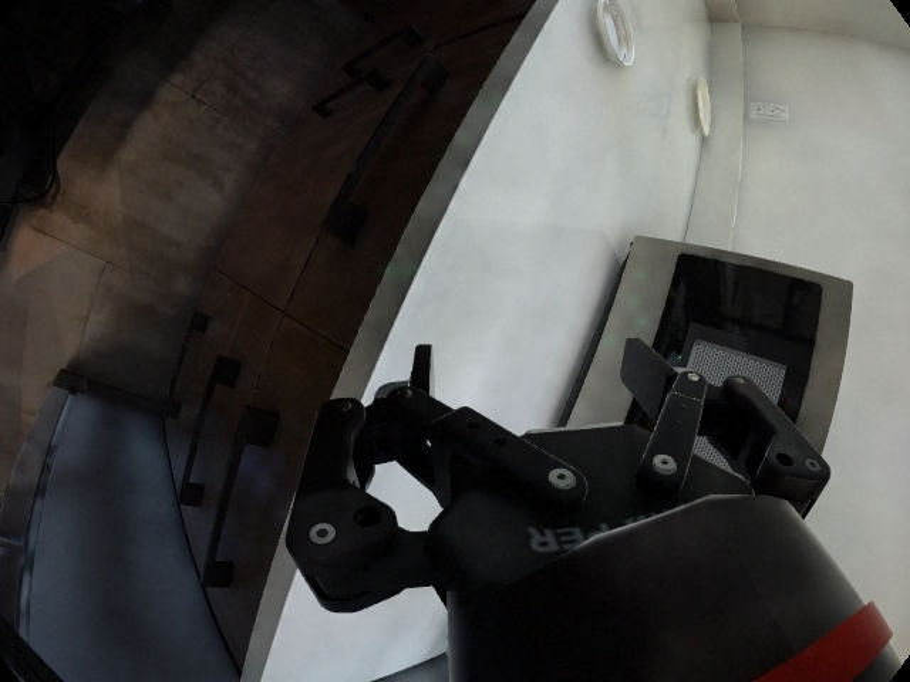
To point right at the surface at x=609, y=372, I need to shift 5.6 inches to the right and 4.8 inches down.
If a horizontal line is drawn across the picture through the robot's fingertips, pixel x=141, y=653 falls below it.
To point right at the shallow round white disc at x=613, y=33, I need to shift 6.6 inches to the right and 11.2 inches up.
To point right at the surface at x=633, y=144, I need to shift 8.4 inches to the right and 5.6 inches up.
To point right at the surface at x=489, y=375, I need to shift 0.0 inches to the left and 3.3 inches down.
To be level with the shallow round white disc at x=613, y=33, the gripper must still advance 11.6 inches.
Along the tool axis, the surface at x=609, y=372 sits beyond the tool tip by 7.5 inches.
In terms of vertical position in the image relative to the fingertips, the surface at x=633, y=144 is further up.
